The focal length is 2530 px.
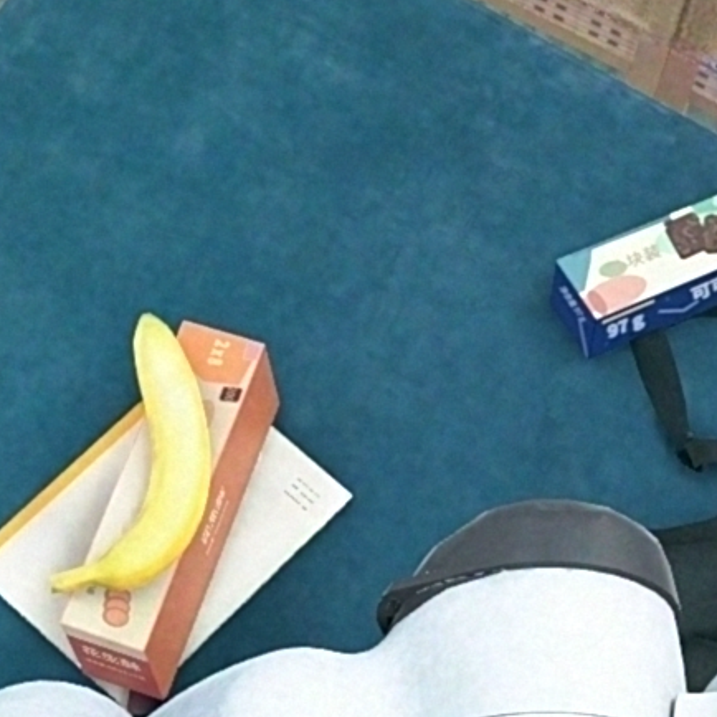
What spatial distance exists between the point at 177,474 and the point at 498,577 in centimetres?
60.3

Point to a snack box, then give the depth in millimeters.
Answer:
[664,283], 1722 millimeters

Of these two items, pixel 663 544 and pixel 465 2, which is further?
pixel 465 2

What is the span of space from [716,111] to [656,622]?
1.70 m

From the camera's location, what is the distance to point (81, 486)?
167.4 cm

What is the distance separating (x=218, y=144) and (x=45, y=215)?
0.14 metres

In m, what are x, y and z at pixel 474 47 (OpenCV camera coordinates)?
(0.085, -0.228, 1.858)

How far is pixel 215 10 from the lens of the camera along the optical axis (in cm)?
185.6

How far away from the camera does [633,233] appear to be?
1.74 meters

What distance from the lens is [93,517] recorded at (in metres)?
1.66

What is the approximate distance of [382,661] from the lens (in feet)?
3.27

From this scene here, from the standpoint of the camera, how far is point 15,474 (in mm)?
1679

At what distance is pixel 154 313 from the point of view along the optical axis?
68.52 inches

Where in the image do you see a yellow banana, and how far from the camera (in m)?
[162, 395], 1.590 m

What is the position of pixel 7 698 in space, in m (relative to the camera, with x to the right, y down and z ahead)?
(-0.169, 0.163, 1.213)

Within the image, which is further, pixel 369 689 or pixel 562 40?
pixel 562 40

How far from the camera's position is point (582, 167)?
5.966 feet

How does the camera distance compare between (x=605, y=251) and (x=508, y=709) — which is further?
(x=605, y=251)

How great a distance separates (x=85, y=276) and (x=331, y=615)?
29.9cm
